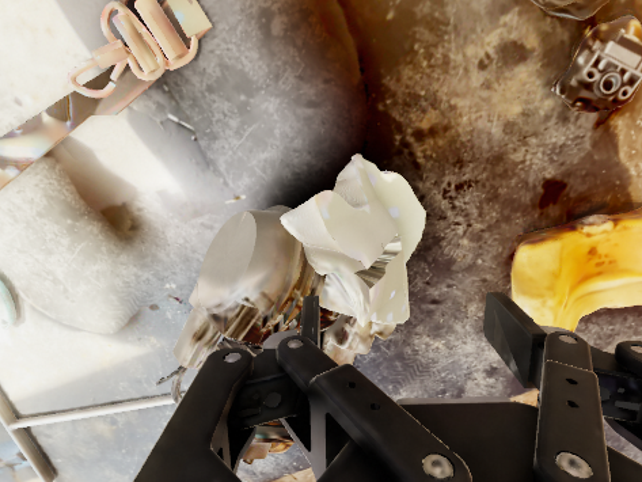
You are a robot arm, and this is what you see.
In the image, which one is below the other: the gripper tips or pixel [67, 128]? The gripper tips appear below pixel [67, 128] in the image.
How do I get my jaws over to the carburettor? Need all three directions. The carburettor is 0.209 m right, 0.142 m up and 0.163 m forward.
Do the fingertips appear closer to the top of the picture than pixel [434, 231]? No.
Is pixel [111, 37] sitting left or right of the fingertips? I'm going with left.
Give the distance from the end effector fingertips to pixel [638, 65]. Distance is 0.308 m.
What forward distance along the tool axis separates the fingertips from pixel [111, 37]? Still 0.185 m.
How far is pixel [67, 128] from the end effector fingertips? Pixel [67, 128] is 0.371 m away.
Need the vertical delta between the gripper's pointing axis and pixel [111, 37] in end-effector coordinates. Estimate: 0.159 m up.
